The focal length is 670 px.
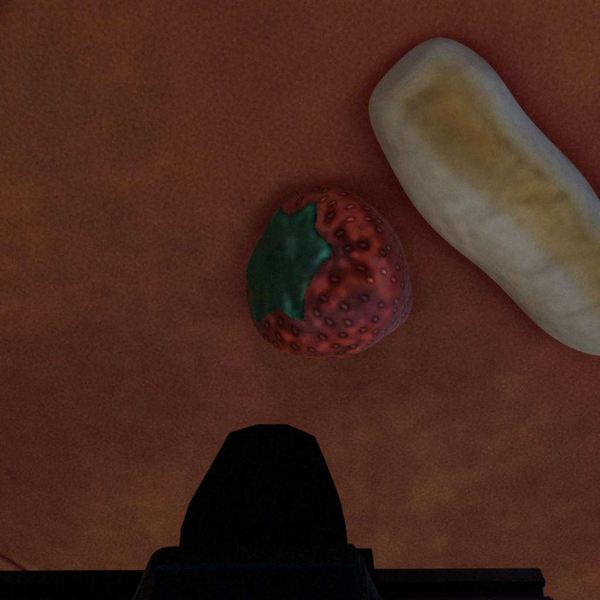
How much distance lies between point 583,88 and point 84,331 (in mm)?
147

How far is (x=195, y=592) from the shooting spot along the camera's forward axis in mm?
82

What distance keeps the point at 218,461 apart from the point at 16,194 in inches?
3.57

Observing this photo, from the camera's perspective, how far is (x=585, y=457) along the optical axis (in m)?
0.212

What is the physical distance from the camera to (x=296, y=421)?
0.672 ft

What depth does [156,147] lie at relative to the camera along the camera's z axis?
170 millimetres

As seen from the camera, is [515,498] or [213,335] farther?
[515,498]

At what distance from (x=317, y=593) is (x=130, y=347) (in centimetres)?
12.5

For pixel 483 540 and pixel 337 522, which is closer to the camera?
pixel 337 522

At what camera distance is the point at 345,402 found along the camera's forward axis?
20.2 cm

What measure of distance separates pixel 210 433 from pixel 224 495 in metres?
0.080

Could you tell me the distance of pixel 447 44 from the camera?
0.147 m

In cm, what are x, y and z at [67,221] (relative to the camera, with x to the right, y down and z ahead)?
(-6.1, -2.1, 17.8)

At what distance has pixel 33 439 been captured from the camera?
0.206 meters

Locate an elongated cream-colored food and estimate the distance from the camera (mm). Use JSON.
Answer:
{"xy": [474, 147], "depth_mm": 150}

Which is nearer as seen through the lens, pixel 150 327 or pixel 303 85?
pixel 303 85

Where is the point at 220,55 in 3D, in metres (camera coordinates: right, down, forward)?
(-0.019, -0.059, 0.161)

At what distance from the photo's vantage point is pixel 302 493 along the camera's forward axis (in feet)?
0.427

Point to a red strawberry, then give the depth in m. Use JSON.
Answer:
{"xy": [312, 261], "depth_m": 0.149}
